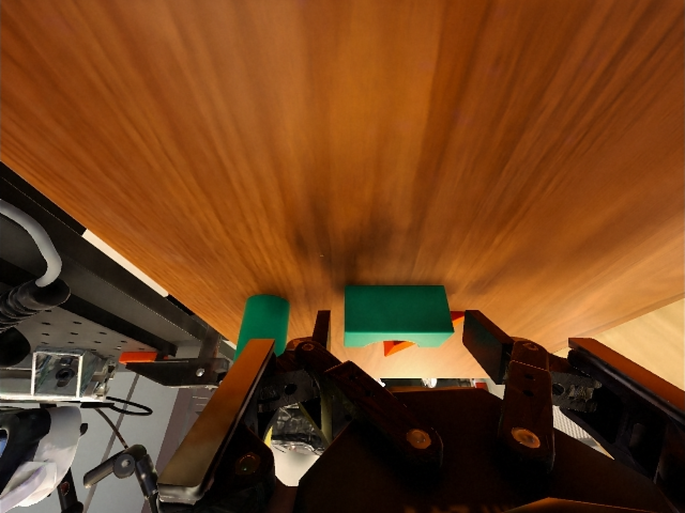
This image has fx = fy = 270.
The distance between the lens and the point at x=497, y=484 is 0.06m.
A string stretched from the point at x=497, y=484 to the point at x=454, y=184 would measure 0.09m.
The depth of the point at x=421, y=368 exceeds that of the point at x=454, y=184 by 0.26m.
The point at x=634, y=413 and the point at x=615, y=322 sit about 0.18m from each other.
The point at x=634, y=413 has a depth from the camera of 0.08m.
The estimated depth of the point at x=197, y=425 from the camera is 0.07m.
